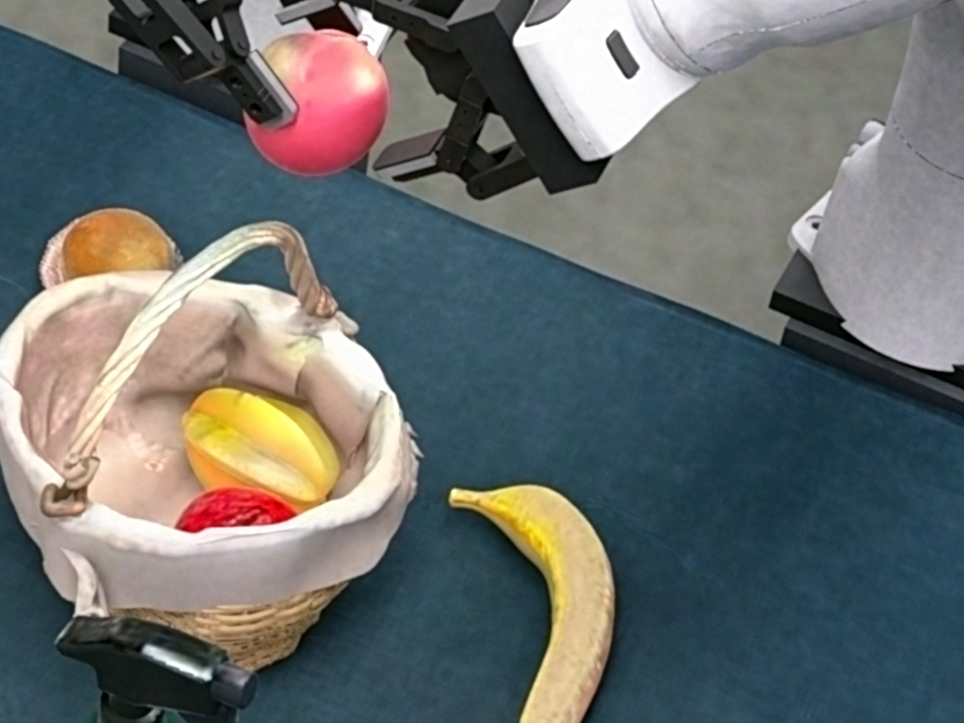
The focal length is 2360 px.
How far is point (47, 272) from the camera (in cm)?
145.7
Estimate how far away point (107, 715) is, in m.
0.936
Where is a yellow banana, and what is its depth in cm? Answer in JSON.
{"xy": [588, 628], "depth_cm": 125.2}
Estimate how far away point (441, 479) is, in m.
1.377
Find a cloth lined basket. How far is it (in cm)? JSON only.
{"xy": [113, 382], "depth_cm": 115.9}
